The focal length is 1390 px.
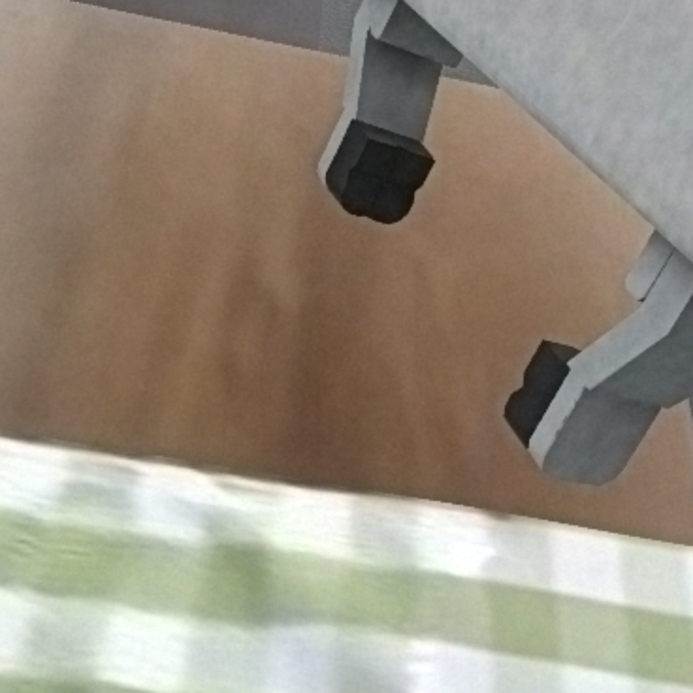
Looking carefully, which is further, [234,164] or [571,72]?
[234,164]

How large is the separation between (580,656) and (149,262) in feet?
0.901

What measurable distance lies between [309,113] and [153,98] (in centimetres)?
8.7

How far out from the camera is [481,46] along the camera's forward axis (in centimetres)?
24.5

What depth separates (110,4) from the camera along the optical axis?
6.860 feet

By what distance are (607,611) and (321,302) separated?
0.669 ft

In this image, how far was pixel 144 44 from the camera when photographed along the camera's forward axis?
31.11 inches

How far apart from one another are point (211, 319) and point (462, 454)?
0.134 m

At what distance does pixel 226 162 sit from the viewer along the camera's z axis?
736 millimetres

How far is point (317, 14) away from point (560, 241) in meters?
1.524

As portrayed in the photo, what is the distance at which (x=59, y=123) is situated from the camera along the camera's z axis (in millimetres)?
730

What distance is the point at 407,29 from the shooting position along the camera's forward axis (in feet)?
0.956

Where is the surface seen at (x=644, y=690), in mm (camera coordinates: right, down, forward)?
(122, 140, 566)

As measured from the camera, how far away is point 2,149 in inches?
27.86

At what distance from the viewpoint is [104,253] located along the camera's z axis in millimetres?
673

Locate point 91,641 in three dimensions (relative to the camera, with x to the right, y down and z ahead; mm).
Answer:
(-95, 110, 533)

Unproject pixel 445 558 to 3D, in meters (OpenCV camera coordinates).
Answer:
(0.042, 0.089, 0.590)

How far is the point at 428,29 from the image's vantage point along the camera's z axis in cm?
29.3

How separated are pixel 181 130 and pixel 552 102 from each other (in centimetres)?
54.1

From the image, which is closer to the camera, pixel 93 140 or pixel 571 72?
pixel 571 72
